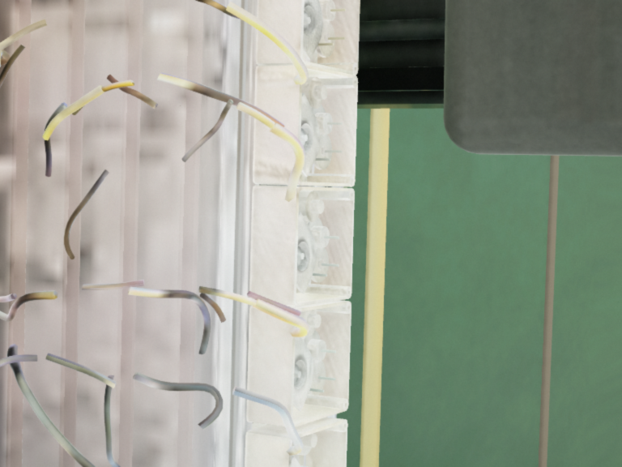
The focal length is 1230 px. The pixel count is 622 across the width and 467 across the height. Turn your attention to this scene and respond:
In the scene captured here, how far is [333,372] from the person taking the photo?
557 millimetres

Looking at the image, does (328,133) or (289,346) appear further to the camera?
(328,133)

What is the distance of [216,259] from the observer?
497 millimetres

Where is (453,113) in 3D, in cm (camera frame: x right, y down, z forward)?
(8.3, -6.9, 71.6)

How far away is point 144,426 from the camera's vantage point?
51.5 cm

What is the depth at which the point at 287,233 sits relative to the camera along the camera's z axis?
1.669 ft

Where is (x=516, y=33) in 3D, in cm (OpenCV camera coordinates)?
(11.6, -11.2, 69.2)

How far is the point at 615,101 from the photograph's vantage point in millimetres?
667

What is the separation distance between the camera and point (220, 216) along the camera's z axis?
0.496 m

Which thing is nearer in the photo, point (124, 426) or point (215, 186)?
point (215, 186)

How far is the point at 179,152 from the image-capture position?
19.85 inches

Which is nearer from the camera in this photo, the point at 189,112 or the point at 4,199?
the point at 189,112

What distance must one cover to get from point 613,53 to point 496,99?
0.071 m

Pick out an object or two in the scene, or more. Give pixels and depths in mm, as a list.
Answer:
- white housing [318, 229]: 544 mm

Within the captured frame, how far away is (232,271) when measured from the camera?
0.506 meters

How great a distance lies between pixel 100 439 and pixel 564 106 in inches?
12.55

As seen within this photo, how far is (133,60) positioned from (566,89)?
0.267m

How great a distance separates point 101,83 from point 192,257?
0.273 feet
